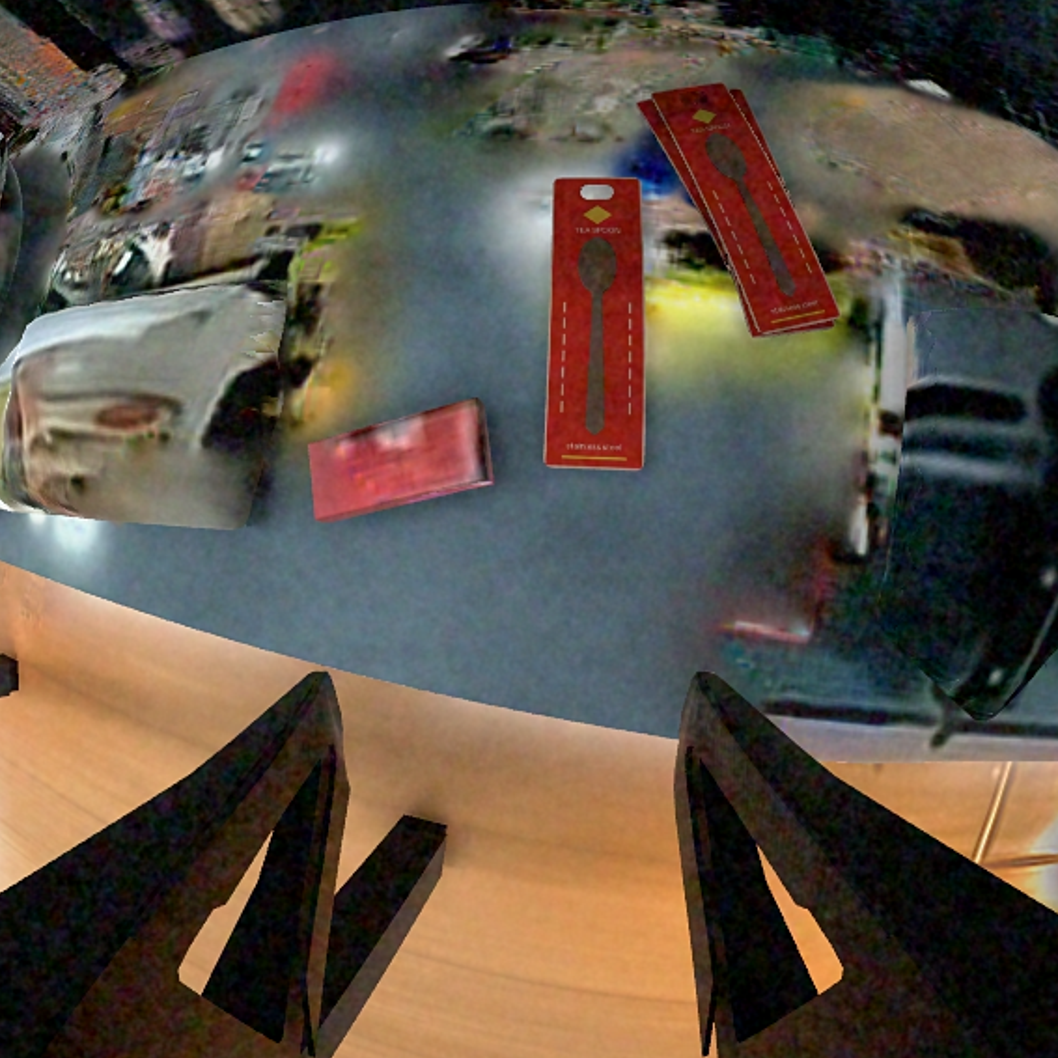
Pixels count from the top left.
[request] What width must the gripper clear to close on the pink box near (426, 439)?
A) 2.1 inches
B) 0.7 inches
C) 1.0 inches
D) 1.5 inches
[reply] D
